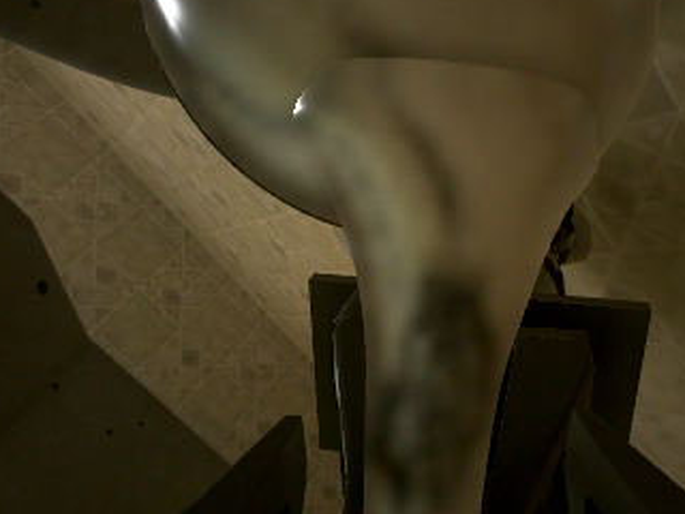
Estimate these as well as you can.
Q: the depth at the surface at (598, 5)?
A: 3.8in
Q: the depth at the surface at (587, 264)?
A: 29.2in
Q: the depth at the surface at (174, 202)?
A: 66.9in
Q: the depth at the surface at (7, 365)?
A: 15.4in
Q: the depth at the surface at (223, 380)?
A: 71.8in
